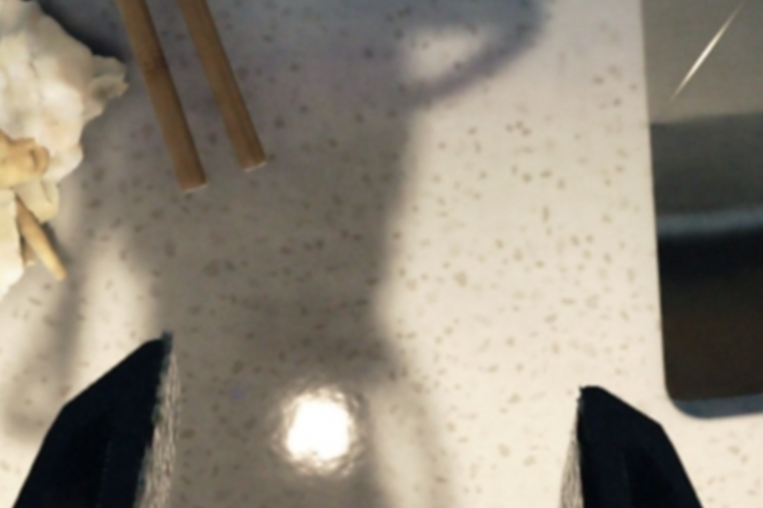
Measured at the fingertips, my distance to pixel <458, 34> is 23 cm.
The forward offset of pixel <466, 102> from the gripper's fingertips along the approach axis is 19 cm.
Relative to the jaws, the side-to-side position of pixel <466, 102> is 3 cm right.
